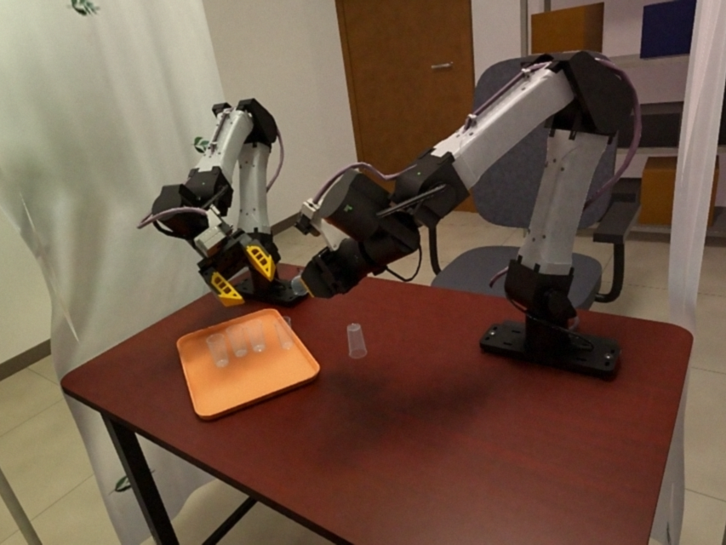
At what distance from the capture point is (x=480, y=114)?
0.66 meters

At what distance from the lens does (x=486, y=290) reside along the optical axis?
161.9 centimetres

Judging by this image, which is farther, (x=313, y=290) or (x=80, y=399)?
(x=80, y=399)

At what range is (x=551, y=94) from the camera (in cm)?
64.5

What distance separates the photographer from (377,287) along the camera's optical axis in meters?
1.15

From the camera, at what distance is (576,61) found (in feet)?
2.04

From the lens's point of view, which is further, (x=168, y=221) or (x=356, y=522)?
(x=168, y=221)

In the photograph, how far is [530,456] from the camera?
649 mm

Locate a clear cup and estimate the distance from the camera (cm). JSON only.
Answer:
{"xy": [218, 355], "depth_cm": 91.0}

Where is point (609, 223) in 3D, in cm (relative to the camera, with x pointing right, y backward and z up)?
(65.9, -141.5, 13.1)

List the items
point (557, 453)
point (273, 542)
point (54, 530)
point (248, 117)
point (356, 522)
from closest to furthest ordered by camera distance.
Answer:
point (356, 522) < point (557, 453) < point (248, 117) < point (273, 542) < point (54, 530)

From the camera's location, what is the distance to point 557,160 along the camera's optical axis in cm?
71.0

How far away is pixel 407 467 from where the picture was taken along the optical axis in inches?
25.88

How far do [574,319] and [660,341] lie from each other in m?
0.13

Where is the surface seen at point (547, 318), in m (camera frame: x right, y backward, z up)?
(0.271, -0.774, -0.069)

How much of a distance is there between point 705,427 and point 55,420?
2.40 meters

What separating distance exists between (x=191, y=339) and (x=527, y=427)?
2.185ft

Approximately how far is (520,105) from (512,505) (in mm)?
471
